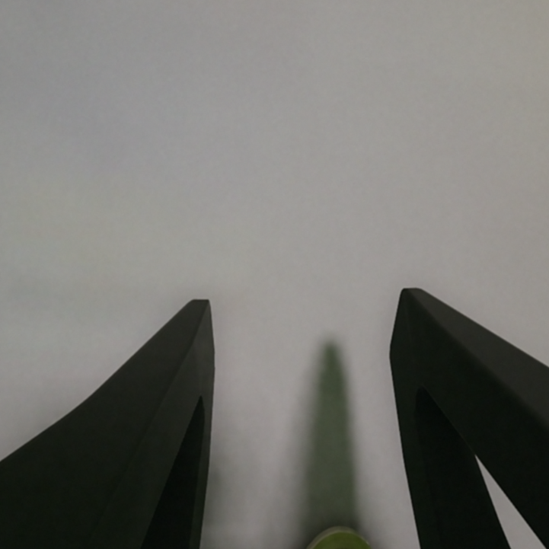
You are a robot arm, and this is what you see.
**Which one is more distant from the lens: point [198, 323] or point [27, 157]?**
Point [27, 157] is further away.

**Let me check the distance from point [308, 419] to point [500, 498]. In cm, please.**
Close to 4.4 cm.

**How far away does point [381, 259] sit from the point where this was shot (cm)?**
11.6 cm, roughly.

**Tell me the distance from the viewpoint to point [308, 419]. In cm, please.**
Roughly 11.0 cm from the viewpoint.

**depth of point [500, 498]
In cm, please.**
Point [500, 498] sits about 10.7 cm away.

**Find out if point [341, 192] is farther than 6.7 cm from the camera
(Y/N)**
Y

